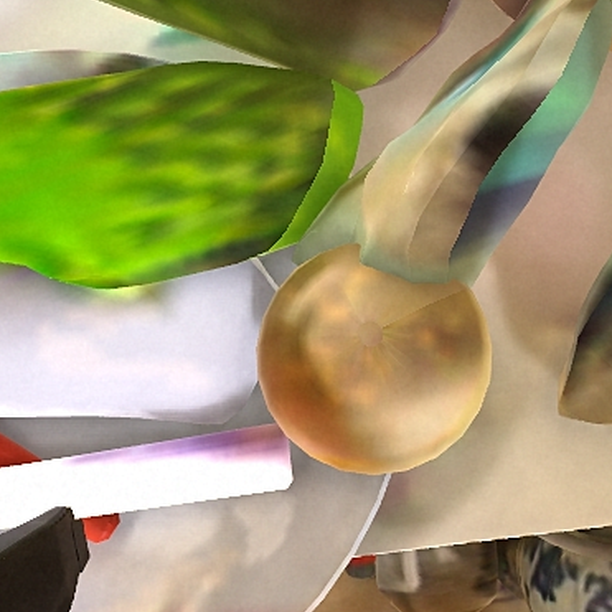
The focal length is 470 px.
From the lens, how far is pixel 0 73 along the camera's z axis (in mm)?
160

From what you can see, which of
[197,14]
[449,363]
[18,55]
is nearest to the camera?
[449,363]

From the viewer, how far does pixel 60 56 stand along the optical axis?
0.160 metres

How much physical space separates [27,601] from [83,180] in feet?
0.329

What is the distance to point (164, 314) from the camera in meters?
0.145

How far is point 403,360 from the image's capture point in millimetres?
104

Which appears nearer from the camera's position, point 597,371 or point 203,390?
point 597,371

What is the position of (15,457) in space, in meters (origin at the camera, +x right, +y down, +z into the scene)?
(-0.080, 0.042, 0.149)

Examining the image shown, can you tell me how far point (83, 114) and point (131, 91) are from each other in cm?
1.5

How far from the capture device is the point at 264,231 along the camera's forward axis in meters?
0.135

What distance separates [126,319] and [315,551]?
0.082 meters

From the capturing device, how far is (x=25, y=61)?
16.0 cm

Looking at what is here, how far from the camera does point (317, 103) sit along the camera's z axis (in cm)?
14.2

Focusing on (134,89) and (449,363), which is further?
(134,89)

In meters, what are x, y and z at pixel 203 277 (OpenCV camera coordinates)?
(-0.029, -0.009, 0.147)

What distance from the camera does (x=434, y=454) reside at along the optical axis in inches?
4.65

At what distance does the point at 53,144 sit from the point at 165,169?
30 millimetres
